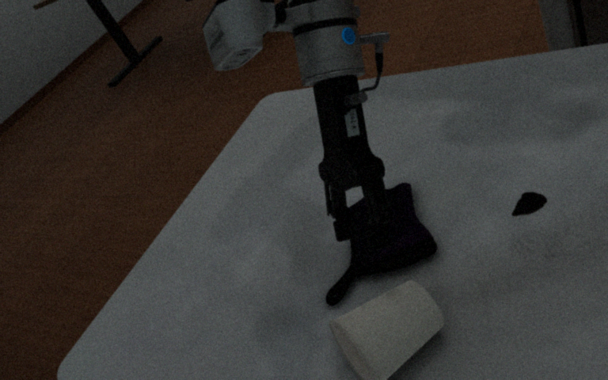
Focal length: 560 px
I'm trying to figure out how much farther back the spot at pixel (248, 166) is than the spot at pixel (349, 297). Any idea? 296mm.
What's the distance to the spot at pixel (602, 283) from the camera position? 474mm.
the depth at the paper cup located at (358, 338)? 461mm.
Quick one: depth of the spot at pixel (563, 60)? 725mm.
